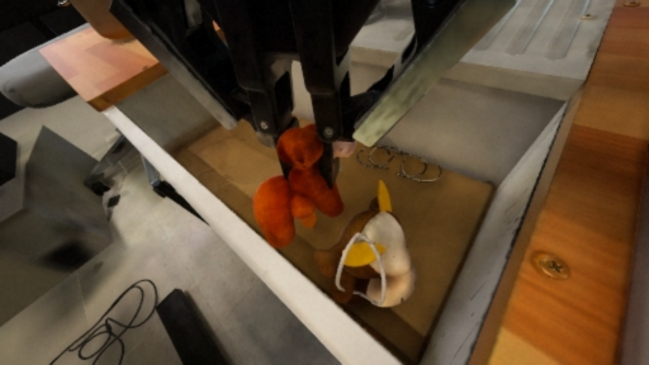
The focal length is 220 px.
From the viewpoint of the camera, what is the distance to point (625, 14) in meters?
0.13

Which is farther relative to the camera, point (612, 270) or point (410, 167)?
point (410, 167)

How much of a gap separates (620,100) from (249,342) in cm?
72.9

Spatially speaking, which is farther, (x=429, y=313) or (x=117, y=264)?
(x=117, y=264)

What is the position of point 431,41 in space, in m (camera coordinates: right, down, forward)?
(0.031, -0.041, 0.062)

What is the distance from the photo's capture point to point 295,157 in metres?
0.11

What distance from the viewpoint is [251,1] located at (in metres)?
0.07

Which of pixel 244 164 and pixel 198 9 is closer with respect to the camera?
pixel 198 9

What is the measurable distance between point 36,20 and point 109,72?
1084 mm

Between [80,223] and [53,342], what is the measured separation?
1.189 feet

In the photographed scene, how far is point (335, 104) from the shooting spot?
88mm

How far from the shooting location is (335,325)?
0.249 feet

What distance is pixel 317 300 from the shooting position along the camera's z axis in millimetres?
81

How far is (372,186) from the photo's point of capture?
196mm

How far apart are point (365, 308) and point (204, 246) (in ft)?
2.56

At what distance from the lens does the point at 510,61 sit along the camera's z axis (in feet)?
0.40

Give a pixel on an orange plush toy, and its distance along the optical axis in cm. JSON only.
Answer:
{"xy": [293, 193], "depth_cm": 13.2}

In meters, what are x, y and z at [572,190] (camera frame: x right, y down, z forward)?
(0.086, 0.003, 0.075)
